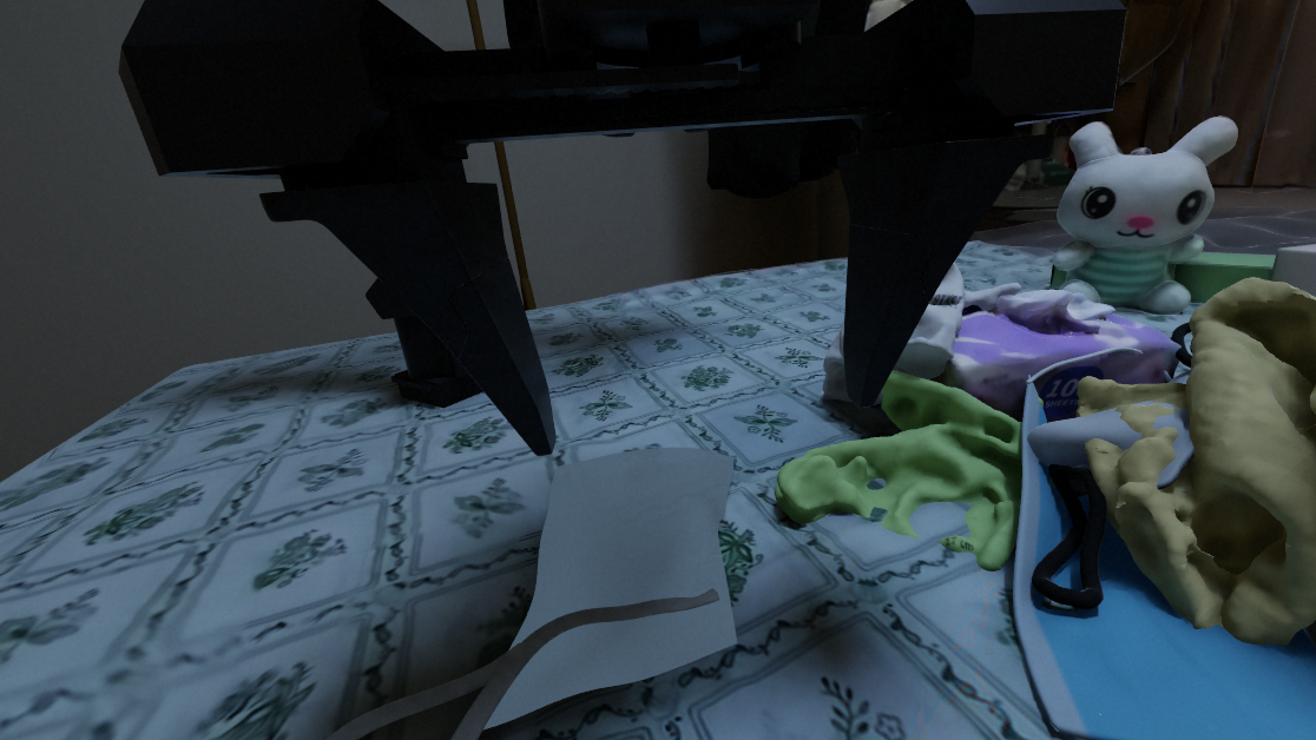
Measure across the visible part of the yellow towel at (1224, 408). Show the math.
Physical span ~ 13.2 cm
Opposite edges: (1210, 627), (1233, 284)
Span in pixels = sqrt((1233 - 1210)**2 + (627 - 284)**2) = 344 px
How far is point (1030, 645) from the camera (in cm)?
18.0
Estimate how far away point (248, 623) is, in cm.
21.8
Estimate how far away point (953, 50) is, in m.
0.127
